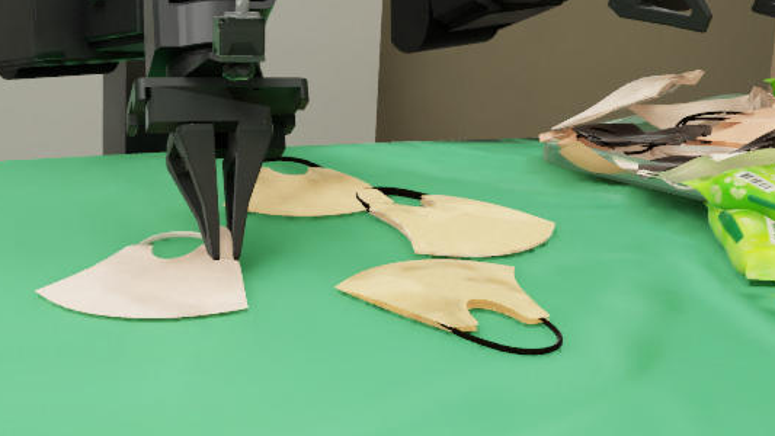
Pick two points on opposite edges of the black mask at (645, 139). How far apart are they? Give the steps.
Physical size ≈ 8.7 cm
Endpoints: (587, 139), (706, 139)
Apparent size = 706 − 587 = 119 px
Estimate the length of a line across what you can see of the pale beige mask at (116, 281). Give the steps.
Physical size ≈ 11.6 cm
Endpoints: (37, 292), (239, 266)
Apparent size = √((239 − 37)² + (292 − 266)²) = 204 px
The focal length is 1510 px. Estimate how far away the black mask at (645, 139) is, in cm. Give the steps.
Depth = focal length × physical size ÷ apparent size = 1510 × 8.7 ÷ 119 = 110.4 cm
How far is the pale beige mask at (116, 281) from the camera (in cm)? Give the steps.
Depth = focal length × physical size ÷ apparent size = 1510 × 11.6 ÷ 204 = 85.9 cm
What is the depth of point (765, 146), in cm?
103.7
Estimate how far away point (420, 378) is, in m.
0.74
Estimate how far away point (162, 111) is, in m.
0.86
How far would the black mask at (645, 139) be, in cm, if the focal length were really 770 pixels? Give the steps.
Depth = focal length × physical size ÷ apparent size = 770 × 8.7 ÷ 119 = 56.3 cm
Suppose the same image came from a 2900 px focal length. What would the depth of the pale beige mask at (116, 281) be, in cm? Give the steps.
Depth = focal length × physical size ÷ apparent size = 2900 × 11.6 ÷ 204 = 164.9 cm
